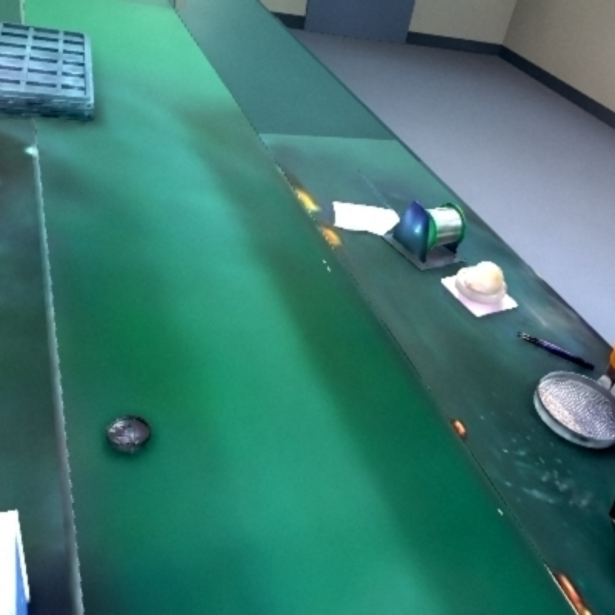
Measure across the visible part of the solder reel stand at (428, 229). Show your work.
Actual span ~ 12.4 cm
Opposite edges: (407, 210), (462, 261)
Span in pixels = sqrt((462 - 407)**2 + (261 - 210)**2) = 75 px
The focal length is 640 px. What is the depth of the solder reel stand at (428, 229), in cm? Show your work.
Distance from the camera = focal length * actual span / span in pixels = 640 * 12.4 / 75 = 105.8 cm
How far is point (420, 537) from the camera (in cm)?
59.0
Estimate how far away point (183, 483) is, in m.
0.577
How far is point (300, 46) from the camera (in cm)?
181.3
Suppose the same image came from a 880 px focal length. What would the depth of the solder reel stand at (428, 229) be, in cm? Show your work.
Distance from the camera = focal length * actual span / span in pixels = 880 * 12.4 / 75 = 145.5 cm
